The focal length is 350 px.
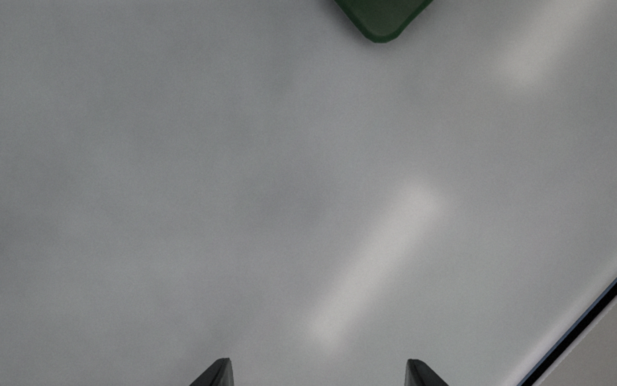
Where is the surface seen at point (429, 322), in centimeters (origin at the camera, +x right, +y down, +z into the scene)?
(5.4, 5.8, 15.7)

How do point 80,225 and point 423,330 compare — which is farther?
point 423,330

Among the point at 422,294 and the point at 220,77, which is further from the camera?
the point at 422,294

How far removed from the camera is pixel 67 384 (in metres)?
0.156

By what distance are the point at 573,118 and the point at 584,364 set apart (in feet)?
5.344

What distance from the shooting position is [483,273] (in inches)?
5.97

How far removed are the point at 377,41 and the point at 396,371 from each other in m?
0.142

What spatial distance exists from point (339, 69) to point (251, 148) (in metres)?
0.043

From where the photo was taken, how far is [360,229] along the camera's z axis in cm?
14.3

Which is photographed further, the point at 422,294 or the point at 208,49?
the point at 422,294

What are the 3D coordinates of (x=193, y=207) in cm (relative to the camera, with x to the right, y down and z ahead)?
(-4.5, 0.6, 13.7)

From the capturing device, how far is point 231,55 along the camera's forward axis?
123mm

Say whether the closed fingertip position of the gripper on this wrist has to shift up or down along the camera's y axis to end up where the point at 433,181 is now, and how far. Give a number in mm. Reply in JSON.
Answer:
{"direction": "up", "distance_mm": 52}

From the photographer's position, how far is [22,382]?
154mm

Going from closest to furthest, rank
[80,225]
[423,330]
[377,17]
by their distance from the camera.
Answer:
[377,17]
[80,225]
[423,330]

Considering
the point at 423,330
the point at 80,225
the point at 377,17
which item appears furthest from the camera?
the point at 423,330

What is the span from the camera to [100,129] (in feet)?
0.417

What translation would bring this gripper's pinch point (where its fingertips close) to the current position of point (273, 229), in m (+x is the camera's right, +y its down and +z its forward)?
(-0.016, -0.033, 0.052)

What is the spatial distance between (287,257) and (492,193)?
0.087 metres

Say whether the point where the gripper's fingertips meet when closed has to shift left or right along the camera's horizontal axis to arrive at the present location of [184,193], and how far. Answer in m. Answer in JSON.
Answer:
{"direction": "left", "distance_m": 0.050}

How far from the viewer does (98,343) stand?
0.495ft

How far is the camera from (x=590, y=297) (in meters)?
0.158

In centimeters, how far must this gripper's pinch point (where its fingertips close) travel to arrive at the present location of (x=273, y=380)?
8.3

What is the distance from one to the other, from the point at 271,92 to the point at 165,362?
4.90 inches

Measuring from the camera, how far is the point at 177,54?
4.80 inches

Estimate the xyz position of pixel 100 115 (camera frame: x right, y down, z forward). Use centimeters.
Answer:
(-7.4, -2.8, 12.6)

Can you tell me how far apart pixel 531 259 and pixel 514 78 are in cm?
7.6
